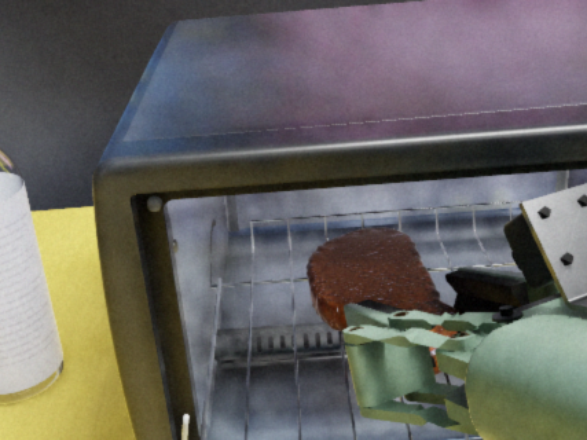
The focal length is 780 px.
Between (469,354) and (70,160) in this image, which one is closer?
(469,354)

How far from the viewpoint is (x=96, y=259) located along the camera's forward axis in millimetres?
635

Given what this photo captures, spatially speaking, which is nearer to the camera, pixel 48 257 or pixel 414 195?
pixel 414 195

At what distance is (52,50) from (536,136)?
0.60 meters

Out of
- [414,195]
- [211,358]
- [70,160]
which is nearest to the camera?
[211,358]

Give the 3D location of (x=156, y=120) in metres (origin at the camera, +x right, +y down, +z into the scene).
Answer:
(-0.055, -0.040, 0.314)

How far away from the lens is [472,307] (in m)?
0.36

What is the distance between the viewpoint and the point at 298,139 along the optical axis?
28.3 centimetres

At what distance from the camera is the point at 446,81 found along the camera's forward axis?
330 millimetres

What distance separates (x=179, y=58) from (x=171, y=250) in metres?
0.13

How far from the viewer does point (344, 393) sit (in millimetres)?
403

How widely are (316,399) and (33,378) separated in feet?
0.59

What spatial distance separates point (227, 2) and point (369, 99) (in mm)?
490

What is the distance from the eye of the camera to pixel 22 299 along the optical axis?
1.469ft

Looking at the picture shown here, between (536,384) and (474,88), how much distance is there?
0.482ft

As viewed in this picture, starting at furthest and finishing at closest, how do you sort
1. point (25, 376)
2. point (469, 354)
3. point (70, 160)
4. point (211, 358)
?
point (70, 160) > point (25, 376) > point (211, 358) > point (469, 354)

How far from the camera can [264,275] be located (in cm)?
52.1

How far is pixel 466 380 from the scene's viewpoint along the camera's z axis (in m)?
0.24

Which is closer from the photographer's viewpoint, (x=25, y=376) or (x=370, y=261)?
(x=370, y=261)

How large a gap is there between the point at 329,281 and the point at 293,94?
0.348 feet

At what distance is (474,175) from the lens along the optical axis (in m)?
0.29

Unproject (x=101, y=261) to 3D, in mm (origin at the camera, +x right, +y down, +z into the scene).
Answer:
(-73, 16, 296)

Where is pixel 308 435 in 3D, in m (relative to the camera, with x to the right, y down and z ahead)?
(0.007, 0.102, 0.369)
